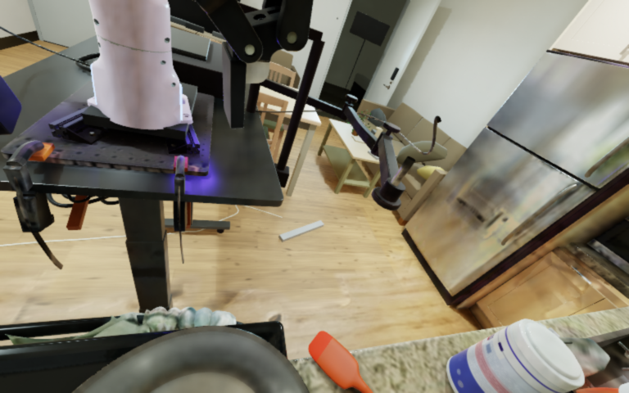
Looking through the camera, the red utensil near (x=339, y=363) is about 0.463 metres away.
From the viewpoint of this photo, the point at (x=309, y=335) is 1.326 metres away.
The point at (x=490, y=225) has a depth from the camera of 1.602 metres.
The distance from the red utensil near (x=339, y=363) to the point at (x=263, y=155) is 0.512 metres.
